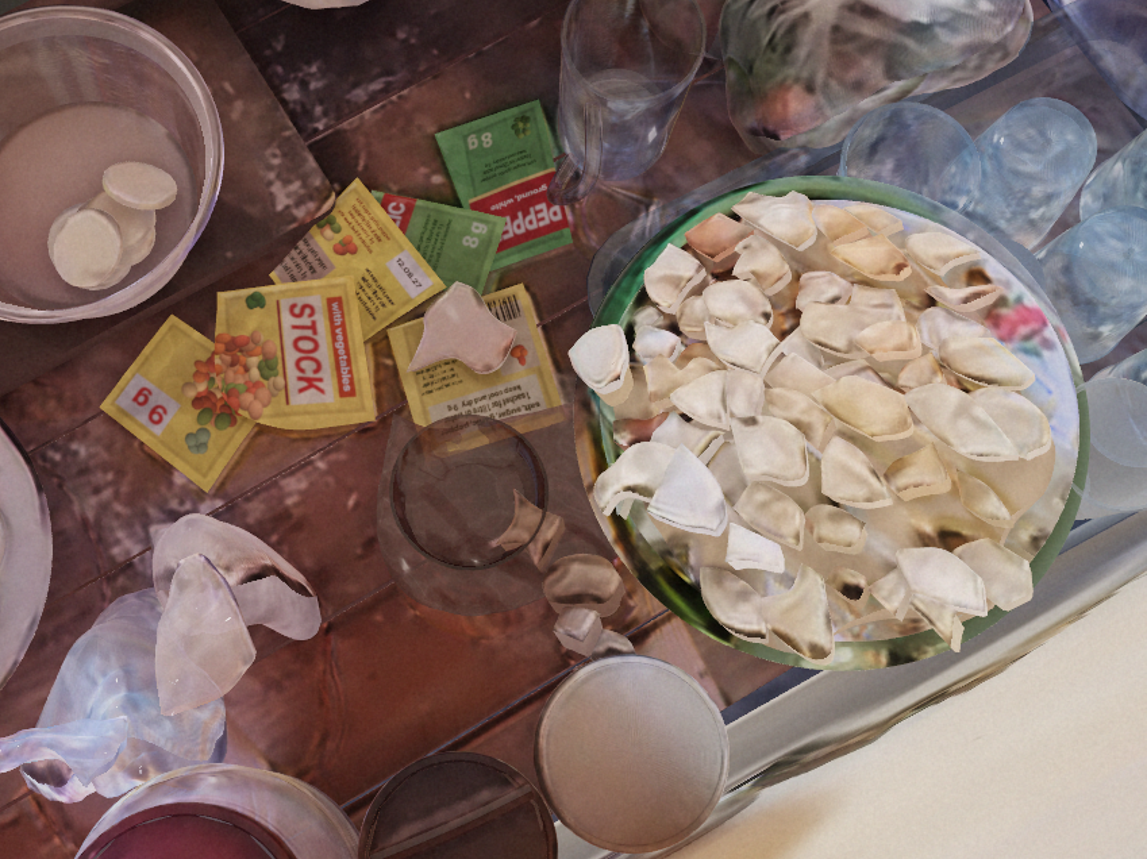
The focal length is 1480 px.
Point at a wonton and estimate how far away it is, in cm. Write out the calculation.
Location: (697, 486)
Edges: (662, 478), (726, 508)
Size in the image = √((726 − 662)² + (508 − 478)²) = 71 px
Real size ≈ 3.2 cm
Distance from the camera = focal length × real size ÷ size in the image = 1480 × 3.2 ÷ 71 = 66.7 cm
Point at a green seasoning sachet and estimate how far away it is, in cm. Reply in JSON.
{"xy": [496, 168], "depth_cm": 87.1}
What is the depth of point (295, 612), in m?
0.762
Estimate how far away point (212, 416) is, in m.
0.833
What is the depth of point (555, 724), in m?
0.691
